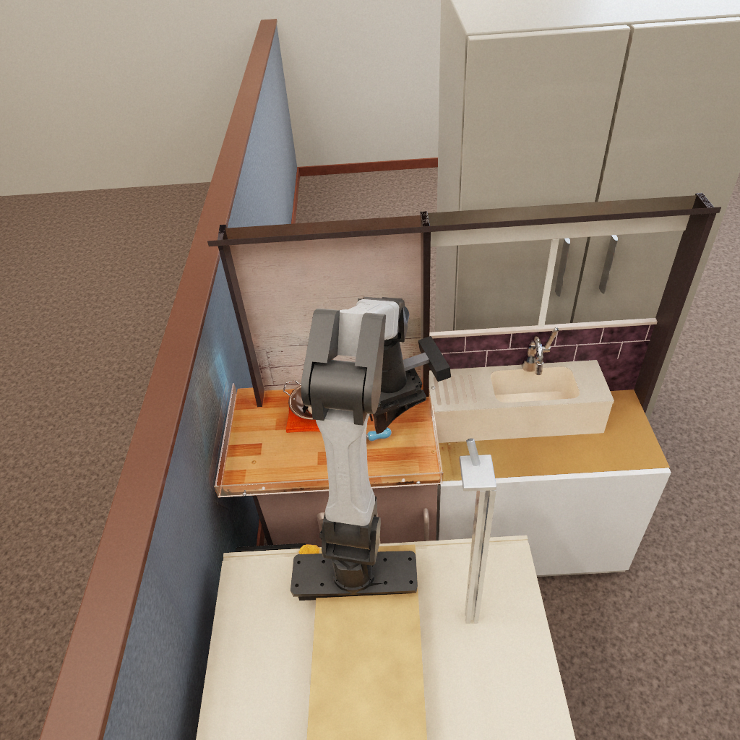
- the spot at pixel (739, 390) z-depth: 195 cm.
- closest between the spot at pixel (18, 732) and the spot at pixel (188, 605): The spot at pixel (188, 605).
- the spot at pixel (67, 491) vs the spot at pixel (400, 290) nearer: The spot at pixel (400, 290).
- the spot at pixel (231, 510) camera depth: 138 cm.
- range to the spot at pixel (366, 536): 93 cm.
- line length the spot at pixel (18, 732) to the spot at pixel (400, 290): 123 cm.
